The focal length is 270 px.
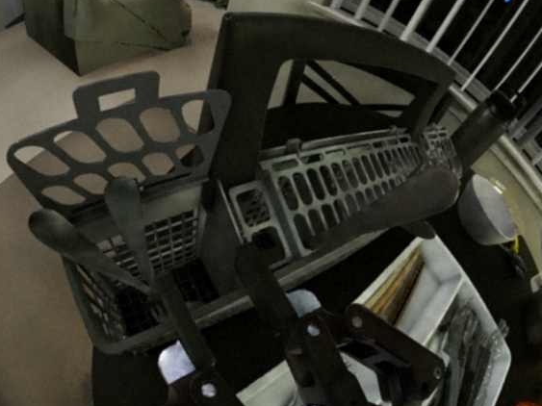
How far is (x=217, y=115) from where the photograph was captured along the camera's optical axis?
105 millimetres

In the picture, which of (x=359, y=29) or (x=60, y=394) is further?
(x=60, y=394)

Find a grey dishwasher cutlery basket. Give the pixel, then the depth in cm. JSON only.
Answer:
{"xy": [256, 63], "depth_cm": 11.2}

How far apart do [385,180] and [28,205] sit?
141.2 centimetres

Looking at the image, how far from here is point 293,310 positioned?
0.092 m

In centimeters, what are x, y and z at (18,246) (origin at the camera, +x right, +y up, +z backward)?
(-109.6, -15.7, -77.9)

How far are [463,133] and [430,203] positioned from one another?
0.530 meters

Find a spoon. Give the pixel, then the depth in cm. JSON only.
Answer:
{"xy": [64, 237], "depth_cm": 9.4}

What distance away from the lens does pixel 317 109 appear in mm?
526

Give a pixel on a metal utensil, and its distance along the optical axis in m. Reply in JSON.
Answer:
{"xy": [417, 196], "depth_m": 0.110}

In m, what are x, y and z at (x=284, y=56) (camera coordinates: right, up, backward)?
(0.006, 0.071, -0.116)

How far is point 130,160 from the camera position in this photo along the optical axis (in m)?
0.101

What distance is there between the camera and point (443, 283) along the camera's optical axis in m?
0.342

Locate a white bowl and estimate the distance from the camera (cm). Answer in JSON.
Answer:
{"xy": [476, 209], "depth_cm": 40.4}

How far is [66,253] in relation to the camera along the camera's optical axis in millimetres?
100

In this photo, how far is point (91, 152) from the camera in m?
1.159

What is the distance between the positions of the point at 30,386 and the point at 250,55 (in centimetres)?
118.8

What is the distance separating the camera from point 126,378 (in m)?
0.185

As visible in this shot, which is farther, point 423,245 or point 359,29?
point 423,245

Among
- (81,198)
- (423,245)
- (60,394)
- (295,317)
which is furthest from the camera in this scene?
(81,198)

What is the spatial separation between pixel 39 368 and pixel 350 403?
3.684 ft
